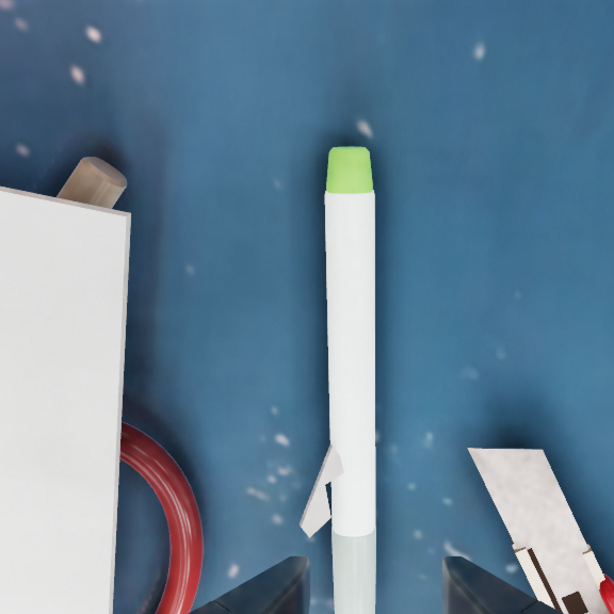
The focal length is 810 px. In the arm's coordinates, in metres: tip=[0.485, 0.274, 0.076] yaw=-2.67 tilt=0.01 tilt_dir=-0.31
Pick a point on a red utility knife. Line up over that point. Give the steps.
Red utility knife: pixel (560, 563)
Spot straight below the gripper: (376, 470)
Gap right in the picture ≈ 0.048 m
Gap up in the picture ≈ -0.022 m
Picture right, in the arm's axes = (cos(yaw), sin(yaw)) = (cos(-2.67), sin(-2.67)) = (-0.891, -0.454)
Picture up, in the arm's axes = (-sin(yaw), cos(yaw)) = (0.454, -0.891)
Move = gap right * picture right + gap up * picture up = 0.048 * (-0.891, -0.454) + (-0.022) * (0.454, -0.891) = (-0.053, -0.002) m
New position = tip + move = (0.485, 0.274) + (-0.053, -0.002) = (0.432, 0.272) m
Length of the move = sqrt((-0.053)^2 + (-0.002)^2) = 0.053 m
Lined up before moving (within 0.02 m)? 0.053 >= 0.02, so no
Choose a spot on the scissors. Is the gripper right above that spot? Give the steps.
Scissors: pixel (173, 503)
Spot straight below the gripper: (376, 470)
Gap right in the picture ≈ -0.051 m
Gap up in the picture ≈ -0.004 m
Picture right, in the arm's axes = (cos(yaw), sin(yaw)) = (cos(-2.67), sin(-2.67)) = (-0.891, -0.454)
Picture up, in the arm's axes = (-sin(yaw), cos(yaw)) = (0.454, -0.891)
Move = gap right * picture right + gap up * picture up = -0.051 * (-0.891, -0.454) + (-0.004) * (0.454, -0.891) = (0.044, 0.027) m
New position = tip + move = (0.485, 0.274) + (0.044, 0.027) = (0.529, 0.301) m
Length of the move = sqrt(0.044^2 + 0.027^2) = 0.052 m
Lined up (within 0.02 m)? 0.052 >= 0.02, so no
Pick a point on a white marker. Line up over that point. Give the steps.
White marker: pixel (354, 291)
Spot straight below the gripper: (376, 470)
Gap right in the picture ≈ -0.005 m
Gap up in the picture ≈ 0.051 m
Picture right, in the arm's axes = (cos(yaw), sin(yaw)) = (cos(-2.67), sin(-2.67)) = (-0.891, -0.454)
Picture up, in the arm's axes = (-sin(yaw), cos(yaw)) = (0.454, -0.891)
Move = gap right * picture right + gap up * picture up = -0.005 * (-0.891, -0.454) + 0.051 * (0.454, -0.891) = (0.028, -0.043) m
New position = tip + move = (0.485, 0.274) + (0.028, -0.043) = (0.513, 0.231) m
Length of the move = sqrt(0.028^2 + (-0.043)^2) = 0.051 m
Lined up before moving (within 0.02 m)? 0.051 >= 0.02, so no
